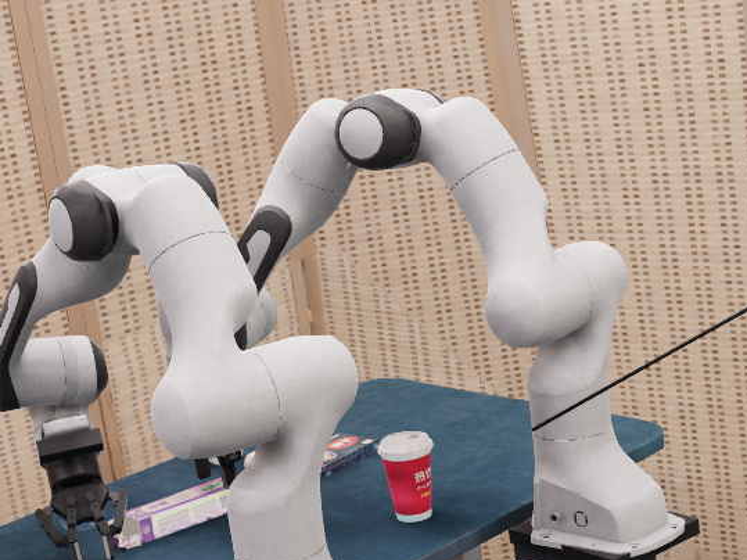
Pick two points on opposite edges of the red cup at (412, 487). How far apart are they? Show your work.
True span ≈ 6.1 cm
Opposite edges: (389, 490), (430, 485)
Span in the image = √((430 - 389)² + (490 - 485)²) = 41 px
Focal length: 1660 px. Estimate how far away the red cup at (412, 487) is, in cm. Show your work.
Distance from the camera = focal length × true span / span in the image = 1660 × 6.1 / 41 = 247.0 cm
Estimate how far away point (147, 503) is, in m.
2.550
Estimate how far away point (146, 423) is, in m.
3.267
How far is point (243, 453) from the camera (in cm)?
285.5
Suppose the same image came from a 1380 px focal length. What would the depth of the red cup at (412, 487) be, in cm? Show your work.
Distance from the camera = focal length × true span / span in the image = 1380 × 6.1 / 41 = 205.3 cm
